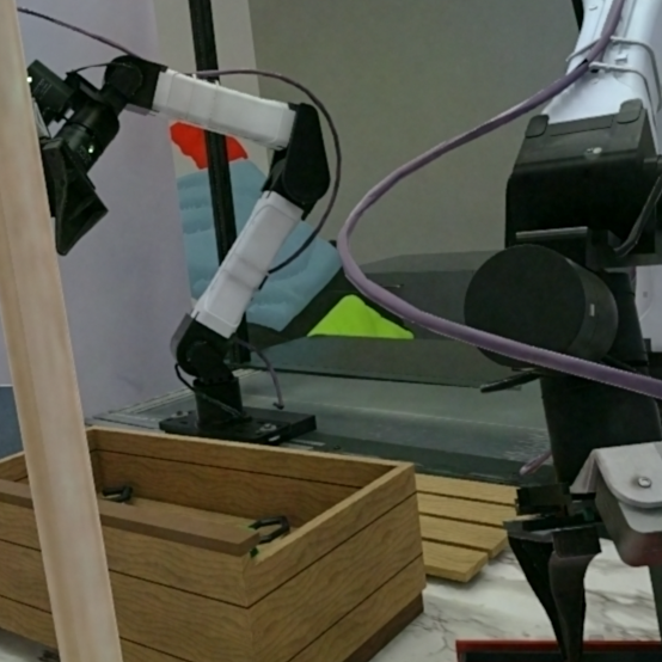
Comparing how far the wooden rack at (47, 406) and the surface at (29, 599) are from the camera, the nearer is the wooden rack at (47, 406).
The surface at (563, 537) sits 40 cm from the camera.
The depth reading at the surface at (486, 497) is 81 cm.
